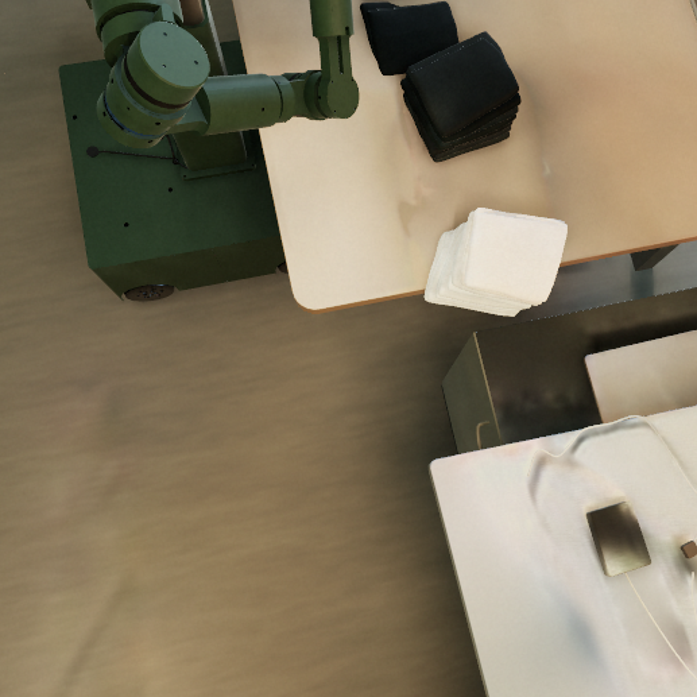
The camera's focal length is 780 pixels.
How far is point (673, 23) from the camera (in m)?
1.613
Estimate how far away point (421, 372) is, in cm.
216.4
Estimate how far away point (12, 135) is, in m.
2.200
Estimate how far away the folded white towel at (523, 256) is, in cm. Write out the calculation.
Real size ≈ 16.0 cm
Endpoints: (469, 246), (559, 263)
Size in the image = √((559 - 469)² + (263 - 246)²) = 92 px
Distance from the camera = focal length · real size / size in the image = 780 · 16.0 / 92 = 135.7 cm
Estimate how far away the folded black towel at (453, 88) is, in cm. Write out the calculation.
Real size ≈ 16.8 cm
Endpoints: (423, 104), (506, 62)
Size in the image = √((506 - 423)² + (104 - 62)²) = 93 px
Distance from the camera = focal length · real size / size in the image = 780 · 16.8 / 93 = 140.9 cm
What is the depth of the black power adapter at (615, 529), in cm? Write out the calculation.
Real size ≈ 11.4 cm
Endpoints: (607, 505), (629, 571)
Size in the image = √((629 - 607)² + (571 - 505)²) = 70 px
Distance from the camera = focal length · real size / size in the image = 780 · 11.4 / 70 = 127.0 cm
